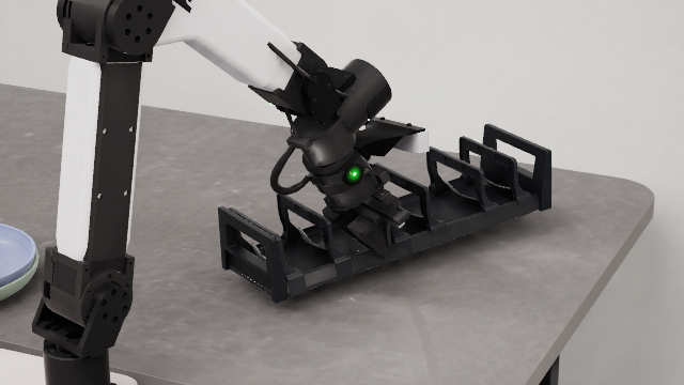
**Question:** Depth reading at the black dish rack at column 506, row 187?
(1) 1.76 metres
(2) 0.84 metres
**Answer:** (1) 1.76 metres

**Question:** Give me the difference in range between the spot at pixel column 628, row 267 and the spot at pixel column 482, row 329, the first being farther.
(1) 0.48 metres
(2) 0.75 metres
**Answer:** (1) 0.48 metres

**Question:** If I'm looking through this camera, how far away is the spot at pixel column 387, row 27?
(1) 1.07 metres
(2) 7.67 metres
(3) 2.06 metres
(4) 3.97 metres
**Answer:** (3) 2.06 metres

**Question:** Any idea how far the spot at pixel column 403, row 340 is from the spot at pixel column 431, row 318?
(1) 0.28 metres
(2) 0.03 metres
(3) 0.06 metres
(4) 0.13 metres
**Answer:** (3) 0.06 metres

